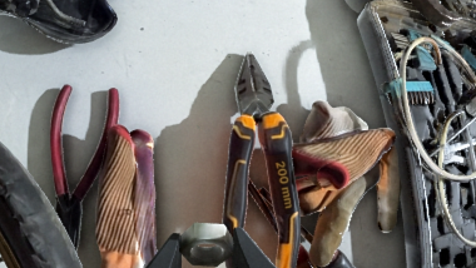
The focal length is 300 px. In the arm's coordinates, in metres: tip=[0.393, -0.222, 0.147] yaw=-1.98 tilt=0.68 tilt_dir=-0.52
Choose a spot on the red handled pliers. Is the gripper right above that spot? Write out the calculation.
Red handled pliers: at (63, 206)
Spot straight below the gripper: (191, 227)
Gap right in the picture ≈ -0.107 m
Gap up in the picture ≈ 0.013 m
Picture right, in the arm's axes = (cos(yaw), sin(yaw)) = (cos(-1.98), sin(-1.98)) = (-0.398, -0.917)
Picture up, in the arm's axes = (-sin(yaw), cos(yaw)) = (0.917, -0.398)
Move = gap right × picture right + gap up × picture up = -0.107 × (-0.398, -0.917) + 0.013 × (0.917, -0.398) = (0.055, 0.093) m
Target = tip + move = (0.393, -0.222) + (0.055, 0.093) = (0.448, -0.129) m
Distance to move = √(0.055² + 0.093²) = 0.108 m
Lined up (within 0.02 m)? 0.108 ≥ 0.02, so no
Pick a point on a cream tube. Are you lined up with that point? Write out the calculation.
Cream tube: at (402, 68)
Spot straight below the gripper: (191, 227)
Gap right in the picture ≈ 0.192 m
Gap up in the picture ≈ 0.138 m
Picture right, in the arm's axes = (cos(yaw), sin(yaw)) = (cos(-1.98), sin(-1.98)) = (-0.398, -0.917)
Picture up, in the arm's axes = (-sin(yaw), cos(yaw)) = (0.917, -0.398)
Move = gap right × picture right + gap up × picture up = 0.192 × (-0.398, -0.917) + 0.138 × (0.917, -0.398) = (0.050, -0.231) m
Target = tip + move = (0.393, -0.222) + (0.050, -0.231) = (0.443, -0.453) m
Distance to move = √(0.050² + (-0.231)²) = 0.236 m
Lined up (within 0.02 m)? 0.236 ≥ 0.02, so no
